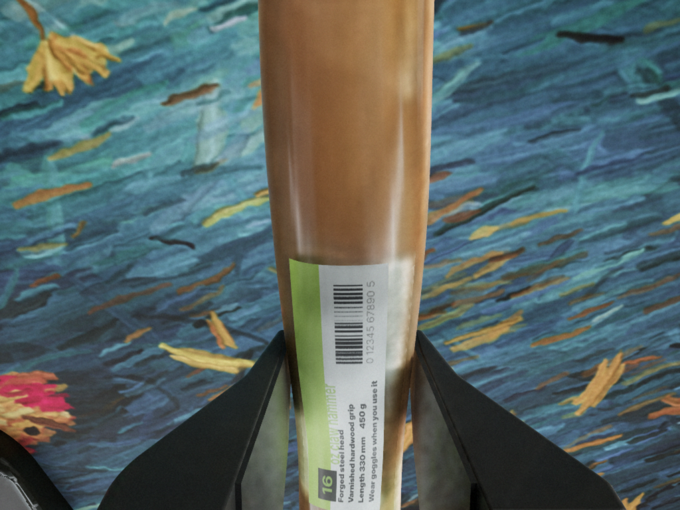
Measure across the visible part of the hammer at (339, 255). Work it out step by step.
Physical size ≈ 3.0 cm
Edge pixels: (274, 255), (424, 255)
Size in pixels = 424 − 274 = 150 px
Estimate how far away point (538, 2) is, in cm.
20.9
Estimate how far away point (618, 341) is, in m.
0.286
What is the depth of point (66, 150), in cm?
23.6
